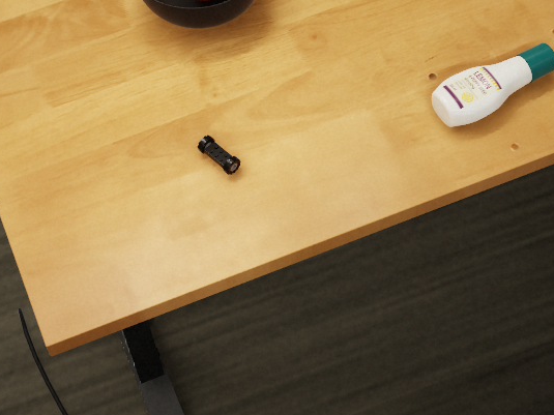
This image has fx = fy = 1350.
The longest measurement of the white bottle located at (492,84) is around 0.12 m.
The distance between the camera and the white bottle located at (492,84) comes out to 1.51 m.
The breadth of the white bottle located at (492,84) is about 0.06 m.
